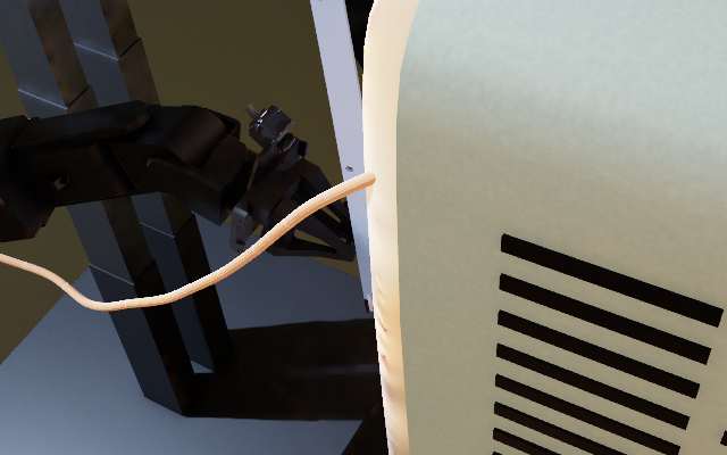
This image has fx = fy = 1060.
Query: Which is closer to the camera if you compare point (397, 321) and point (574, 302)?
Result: Point (574, 302).
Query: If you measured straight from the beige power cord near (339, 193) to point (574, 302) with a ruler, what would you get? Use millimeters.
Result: 116 mm.
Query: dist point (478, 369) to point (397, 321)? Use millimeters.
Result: 46 mm.
